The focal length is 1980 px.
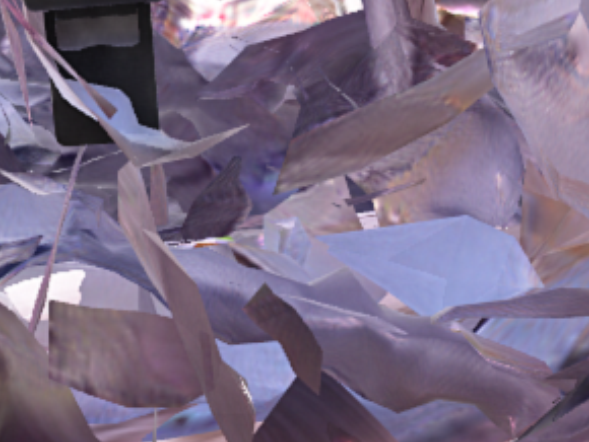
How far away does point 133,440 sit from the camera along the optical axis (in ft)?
2.005

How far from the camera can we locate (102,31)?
389mm

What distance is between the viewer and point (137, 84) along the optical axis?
41.1 centimetres

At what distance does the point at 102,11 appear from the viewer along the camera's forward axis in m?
0.386

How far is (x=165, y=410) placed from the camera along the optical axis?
61.1 centimetres

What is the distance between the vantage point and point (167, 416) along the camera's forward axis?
61.1 cm

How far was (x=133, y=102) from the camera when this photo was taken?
1.356 ft

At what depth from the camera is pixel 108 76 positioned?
1.342ft

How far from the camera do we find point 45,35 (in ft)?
1.319

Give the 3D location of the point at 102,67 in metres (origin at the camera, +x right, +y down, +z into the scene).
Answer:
(-0.040, -0.032, 0.408)
